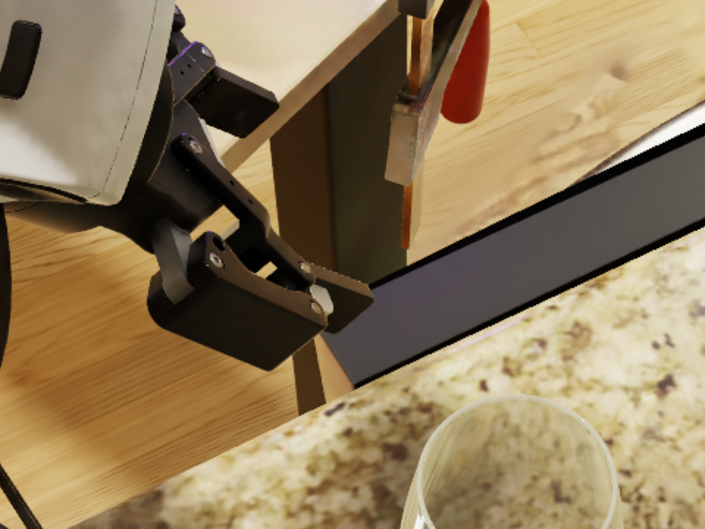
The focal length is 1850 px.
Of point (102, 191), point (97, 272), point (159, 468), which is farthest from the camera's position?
point (97, 272)

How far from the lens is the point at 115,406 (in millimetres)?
1794

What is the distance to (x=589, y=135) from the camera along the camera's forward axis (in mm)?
1944

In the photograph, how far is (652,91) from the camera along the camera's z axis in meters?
1.97

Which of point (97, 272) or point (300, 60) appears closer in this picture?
point (300, 60)

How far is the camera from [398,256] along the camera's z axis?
1.23 meters

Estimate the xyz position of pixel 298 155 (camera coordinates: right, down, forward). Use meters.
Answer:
(-0.031, -0.063, 1.072)

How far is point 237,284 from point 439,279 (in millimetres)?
285

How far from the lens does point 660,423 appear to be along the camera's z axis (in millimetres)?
756

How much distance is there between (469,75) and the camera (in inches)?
39.40

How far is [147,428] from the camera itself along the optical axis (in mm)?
1780

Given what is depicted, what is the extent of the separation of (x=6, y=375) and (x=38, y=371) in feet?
0.10

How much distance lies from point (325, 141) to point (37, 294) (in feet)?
2.90

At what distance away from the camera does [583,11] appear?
203.4cm

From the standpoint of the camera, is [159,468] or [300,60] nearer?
[300,60]

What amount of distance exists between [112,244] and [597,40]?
570 mm

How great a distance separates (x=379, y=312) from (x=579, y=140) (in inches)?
44.21

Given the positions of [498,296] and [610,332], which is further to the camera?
[498,296]

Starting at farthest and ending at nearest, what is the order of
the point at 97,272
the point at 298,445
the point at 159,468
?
the point at 97,272 → the point at 159,468 → the point at 298,445

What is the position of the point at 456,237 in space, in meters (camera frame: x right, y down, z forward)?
(0.105, -0.028, 1.883)

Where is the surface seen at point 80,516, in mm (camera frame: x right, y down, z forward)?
(-254, 235, 1733)

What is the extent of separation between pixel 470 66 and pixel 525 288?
0.606 feet

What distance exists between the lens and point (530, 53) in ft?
6.58
